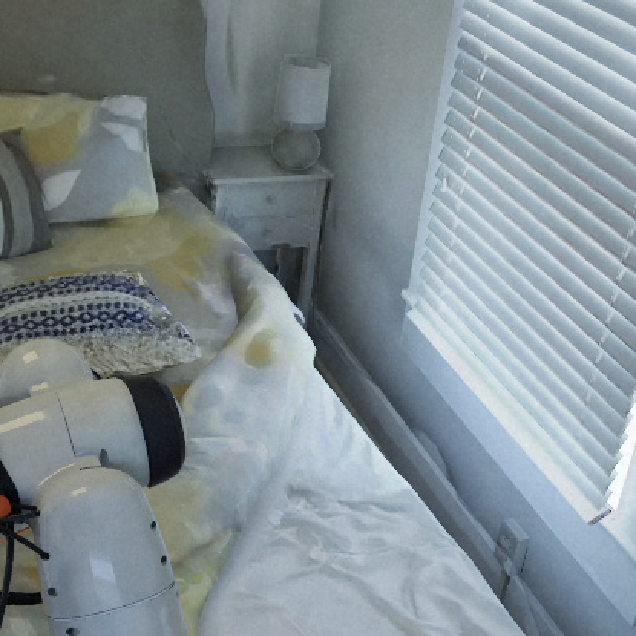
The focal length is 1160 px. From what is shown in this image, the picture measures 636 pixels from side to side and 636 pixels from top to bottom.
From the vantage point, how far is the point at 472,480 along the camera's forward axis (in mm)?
2986

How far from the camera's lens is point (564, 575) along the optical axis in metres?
2.63

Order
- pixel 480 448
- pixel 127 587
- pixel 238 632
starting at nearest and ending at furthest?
pixel 127 587 → pixel 238 632 → pixel 480 448

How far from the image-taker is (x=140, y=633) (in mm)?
928

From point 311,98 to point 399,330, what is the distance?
717mm

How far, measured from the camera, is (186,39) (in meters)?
3.24

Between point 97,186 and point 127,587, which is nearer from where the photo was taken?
point 127,587

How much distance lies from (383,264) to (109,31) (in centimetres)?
100.8

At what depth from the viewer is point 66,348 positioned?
43.90 inches

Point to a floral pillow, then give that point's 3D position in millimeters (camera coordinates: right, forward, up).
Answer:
[83,141], at (-597, 2931, 449)

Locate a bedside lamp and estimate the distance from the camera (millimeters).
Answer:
(311, 94), 3347 millimeters

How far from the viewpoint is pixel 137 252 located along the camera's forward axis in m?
2.83

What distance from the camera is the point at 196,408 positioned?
223.2 centimetres

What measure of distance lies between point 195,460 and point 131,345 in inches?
17.29

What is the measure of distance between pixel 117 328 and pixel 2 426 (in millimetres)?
1342

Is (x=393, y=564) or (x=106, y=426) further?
(x=393, y=564)

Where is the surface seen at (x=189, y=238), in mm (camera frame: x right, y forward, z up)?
(-324, 2906, 201)

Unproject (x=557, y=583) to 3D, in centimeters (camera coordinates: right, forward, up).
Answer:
(54.4, 265.9, -60.4)

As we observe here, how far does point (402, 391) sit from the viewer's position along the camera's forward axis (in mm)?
3327
